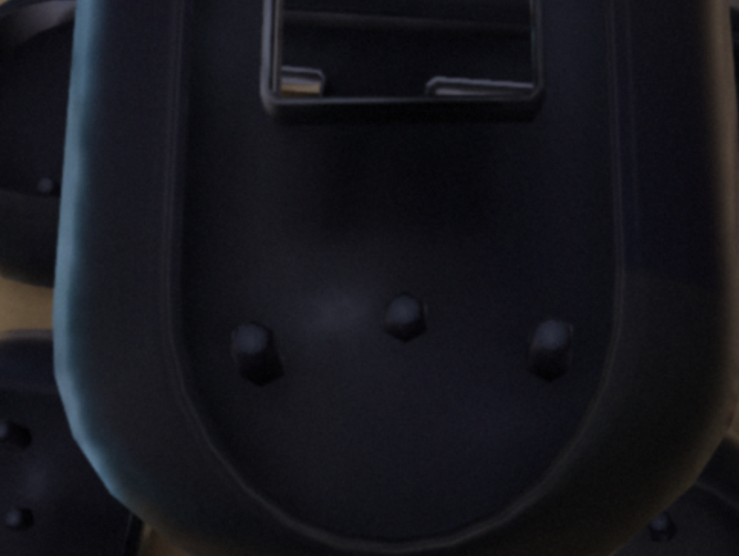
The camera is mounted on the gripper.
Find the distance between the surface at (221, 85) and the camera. Roughly 0.142m.
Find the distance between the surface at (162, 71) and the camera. Roughly 0.126m.
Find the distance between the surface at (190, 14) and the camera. Roughly 0.127m.
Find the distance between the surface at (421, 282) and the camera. Roughly 0.133m.
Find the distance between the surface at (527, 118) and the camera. Roughly 0.138m.
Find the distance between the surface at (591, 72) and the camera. Roughly 0.140m.
